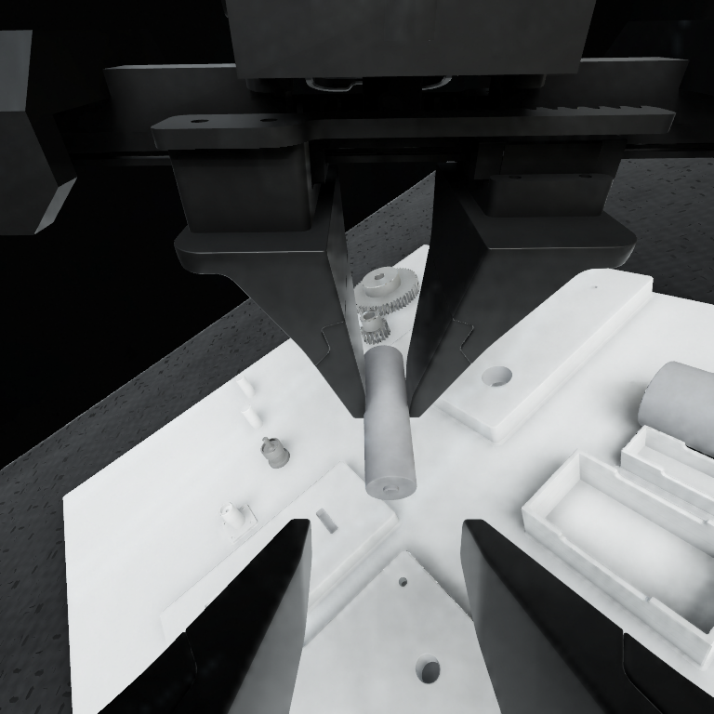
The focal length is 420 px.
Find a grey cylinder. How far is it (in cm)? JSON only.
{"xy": [389, 389], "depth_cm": 13.2}
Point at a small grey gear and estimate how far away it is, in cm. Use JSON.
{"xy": [370, 327], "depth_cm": 32.1}
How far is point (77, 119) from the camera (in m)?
0.083
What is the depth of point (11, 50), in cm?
6.1
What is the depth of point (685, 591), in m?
0.150
